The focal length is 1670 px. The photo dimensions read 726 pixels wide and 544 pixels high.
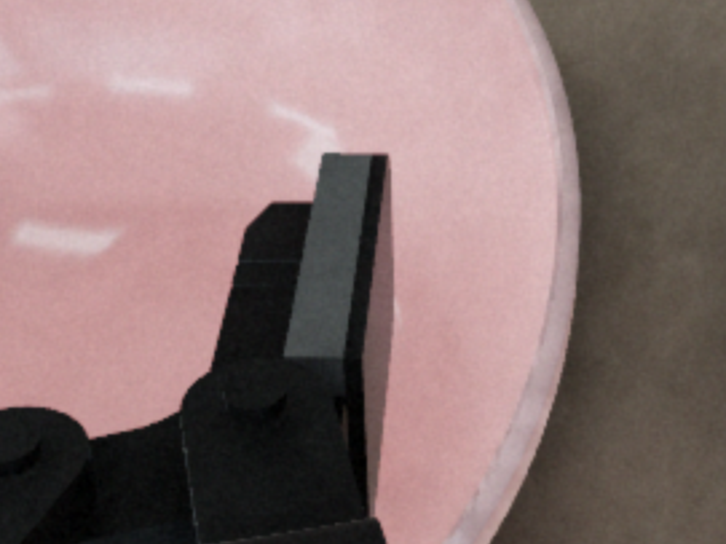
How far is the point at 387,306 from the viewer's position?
0.169 m

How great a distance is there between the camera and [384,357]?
16.6cm

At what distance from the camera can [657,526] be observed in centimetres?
22.8

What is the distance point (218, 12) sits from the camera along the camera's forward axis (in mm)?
251

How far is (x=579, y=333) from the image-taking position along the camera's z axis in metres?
0.243

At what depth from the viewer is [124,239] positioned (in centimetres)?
26.5

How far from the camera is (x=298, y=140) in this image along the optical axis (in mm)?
255

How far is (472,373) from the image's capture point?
227 mm

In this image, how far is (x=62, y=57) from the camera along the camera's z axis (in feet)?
0.847
